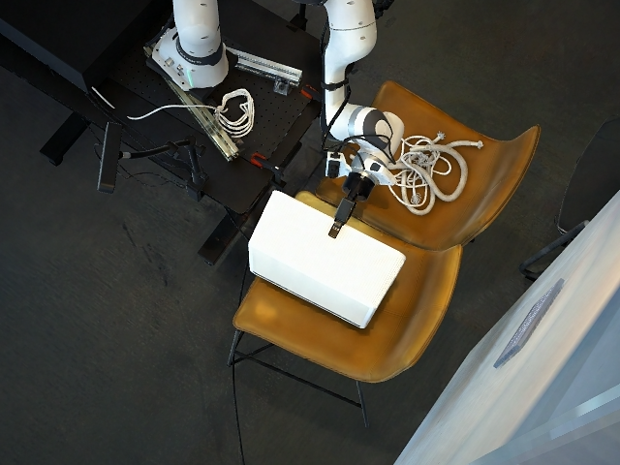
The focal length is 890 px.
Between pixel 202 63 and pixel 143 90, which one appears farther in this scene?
pixel 143 90

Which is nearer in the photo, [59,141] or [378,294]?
[378,294]

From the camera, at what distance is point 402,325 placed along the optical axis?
244.9cm

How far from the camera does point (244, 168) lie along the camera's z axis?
2521mm

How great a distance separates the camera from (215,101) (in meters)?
2.580

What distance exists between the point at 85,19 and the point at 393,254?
111.5 centimetres

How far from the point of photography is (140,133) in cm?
254.4

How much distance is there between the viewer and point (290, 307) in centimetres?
248.5

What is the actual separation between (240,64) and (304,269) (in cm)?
71.4

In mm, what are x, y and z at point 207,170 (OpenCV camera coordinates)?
(-289, -177, 2514)

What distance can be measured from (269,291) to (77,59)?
0.841 metres

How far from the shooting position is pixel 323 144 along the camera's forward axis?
2.192 metres

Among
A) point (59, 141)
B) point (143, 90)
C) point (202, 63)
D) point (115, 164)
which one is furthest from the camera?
point (59, 141)

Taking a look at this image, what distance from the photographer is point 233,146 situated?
2490 millimetres

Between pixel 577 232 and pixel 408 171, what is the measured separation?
1.941 feet

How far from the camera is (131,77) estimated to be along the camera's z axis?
259.4 centimetres

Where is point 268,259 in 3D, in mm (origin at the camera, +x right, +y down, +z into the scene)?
(-105, 68, 2271)
